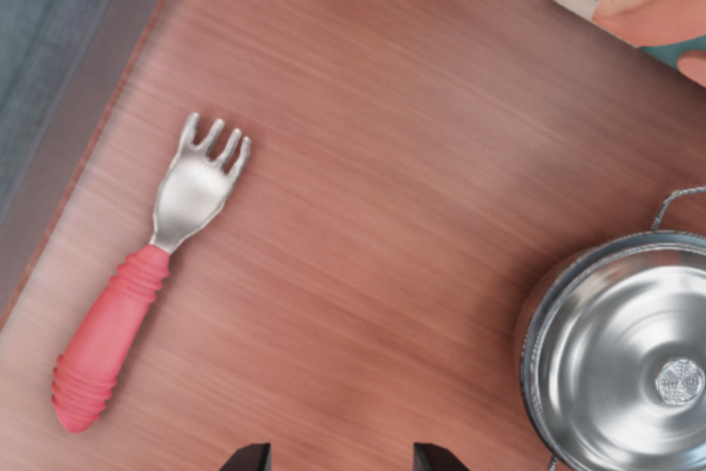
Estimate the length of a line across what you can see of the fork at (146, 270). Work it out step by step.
True size: about 12.0 cm
Endpoints: (62, 425), (208, 158)
Size in pixels = sqrt((208 - 62)^2 + (425 - 158)^2) = 304 px
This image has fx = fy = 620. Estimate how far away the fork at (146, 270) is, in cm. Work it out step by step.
Depth = focal length * true size / size in pixels = 620 * 12.0 / 304 = 24.5 cm
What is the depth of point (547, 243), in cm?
25.5
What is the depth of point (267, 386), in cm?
26.0
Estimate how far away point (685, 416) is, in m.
0.22
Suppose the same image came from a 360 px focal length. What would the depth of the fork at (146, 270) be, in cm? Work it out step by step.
Depth = focal length * true size / size in pixels = 360 * 12.0 / 304 = 14.2 cm
